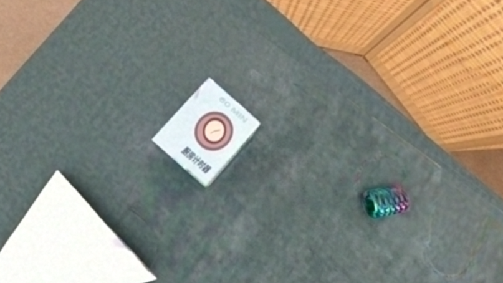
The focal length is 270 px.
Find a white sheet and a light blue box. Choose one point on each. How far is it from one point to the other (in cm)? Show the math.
White sheet: pixel (40, 271), depth ≈ 28.2 cm
Light blue box: pixel (207, 147), depth ≈ 27.1 cm
Gap across the image ≈ 22.0 cm
Depth gap = 28.2 - 27.1 = 1.1 cm
Distance = sqrt(gap across the image^2 + depth gap^2) = sqrt(22.0^2 + 1.1^2) = 22.0 cm
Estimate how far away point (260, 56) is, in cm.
35.8
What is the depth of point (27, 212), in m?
0.320
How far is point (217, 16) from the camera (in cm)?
36.0
